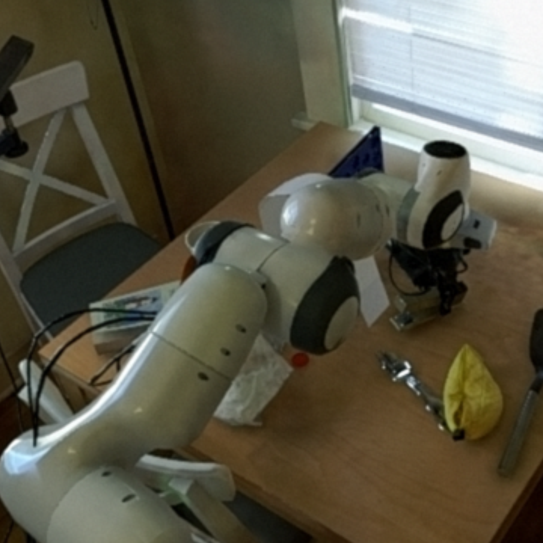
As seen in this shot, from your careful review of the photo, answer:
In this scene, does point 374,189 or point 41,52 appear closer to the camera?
point 374,189

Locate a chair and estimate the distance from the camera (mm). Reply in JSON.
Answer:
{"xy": [119, 245], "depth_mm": 2299}

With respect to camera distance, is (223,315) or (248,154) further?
(248,154)

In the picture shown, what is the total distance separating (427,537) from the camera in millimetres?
1272

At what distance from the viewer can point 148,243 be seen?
229.4 centimetres

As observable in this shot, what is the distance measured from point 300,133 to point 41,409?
1.153 meters

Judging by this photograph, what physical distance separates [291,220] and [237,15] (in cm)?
127.9

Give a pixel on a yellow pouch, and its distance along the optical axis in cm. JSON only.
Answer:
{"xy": [466, 395], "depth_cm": 138.1}

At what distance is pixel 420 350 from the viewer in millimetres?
1542

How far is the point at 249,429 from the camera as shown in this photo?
4.833 feet

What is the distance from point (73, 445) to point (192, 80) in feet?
5.605

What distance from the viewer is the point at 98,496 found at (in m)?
0.892

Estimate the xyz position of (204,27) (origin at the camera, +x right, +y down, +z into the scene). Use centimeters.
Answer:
(-17.5, -64.0, 230.2)

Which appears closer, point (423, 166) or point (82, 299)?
point (423, 166)

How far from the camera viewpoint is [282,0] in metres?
2.054

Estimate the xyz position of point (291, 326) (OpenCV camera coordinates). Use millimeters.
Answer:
(23, 62, 987)

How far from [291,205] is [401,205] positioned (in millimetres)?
319

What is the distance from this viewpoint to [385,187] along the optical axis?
4.412ft

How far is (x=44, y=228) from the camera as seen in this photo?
255.6 cm
